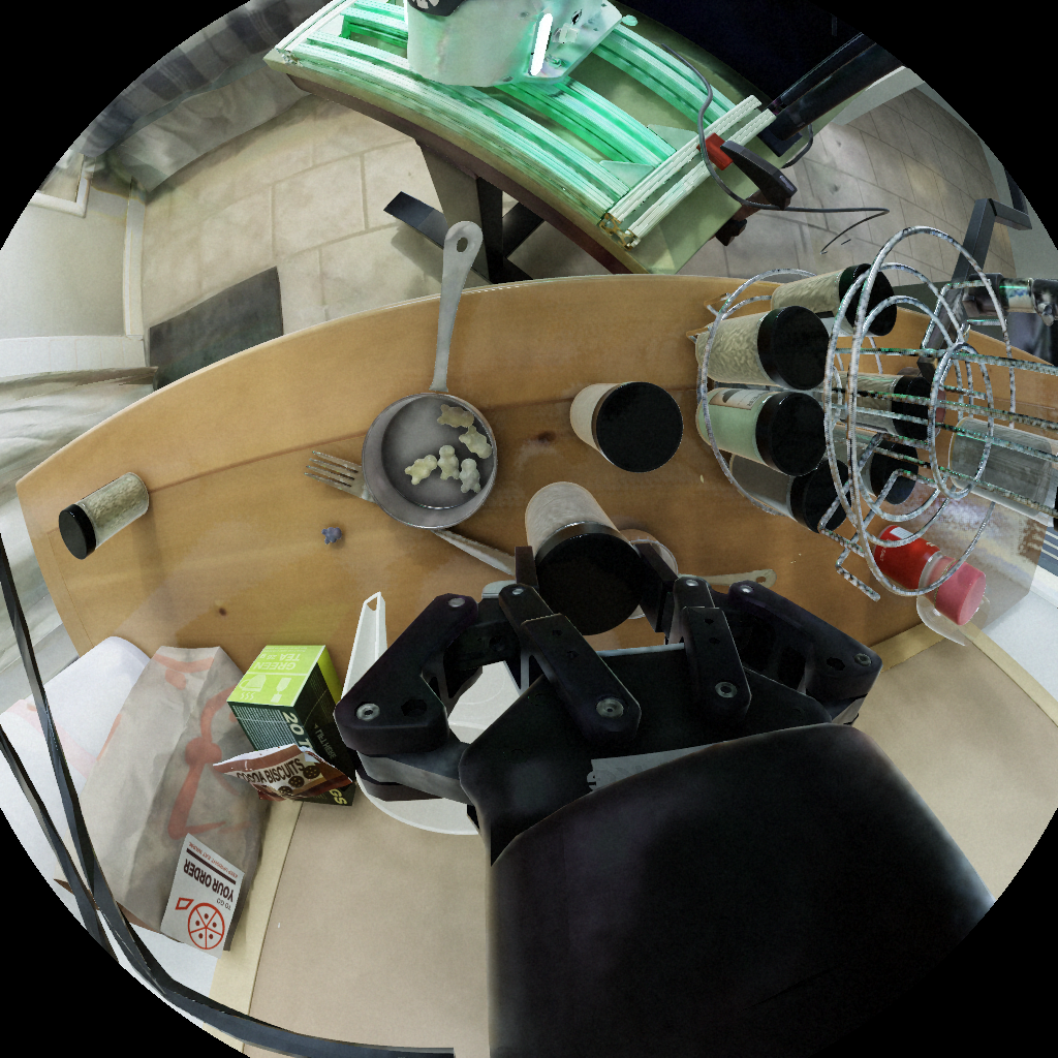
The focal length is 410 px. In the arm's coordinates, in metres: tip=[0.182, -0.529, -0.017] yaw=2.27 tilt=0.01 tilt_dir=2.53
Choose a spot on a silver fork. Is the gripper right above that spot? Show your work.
Silver fork: at (363, 490)
Where the gripper would land: (580, 562)
Offset right in the picture ~ -0.135 m
Offset up in the picture ~ 0.006 m
Picture right, in the arm's axes = (cos(yaw), sin(yaw)) = (cos(2.27), sin(2.27)) = (-0.644, 0.765)
Picture up, in the arm's axes = (-sin(yaw), cos(yaw)) = (-0.765, -0.644)
Move = offset right * picture right + offset up * picture up = -0.135 * (-0.644, 0.765) + 0.006 * (-0.765, -0.644) = (0.082, -0.107) m
Goal = tip + move = (0.182, -0.529) + (0.082, -0.107) = (0.264, -0.636) m
Length of the move = sqrt(0.082**2 + (-0.107)**2) = 0.135 m
Lined up (within 0.02 m)? 0.135 >= 0.02, so no
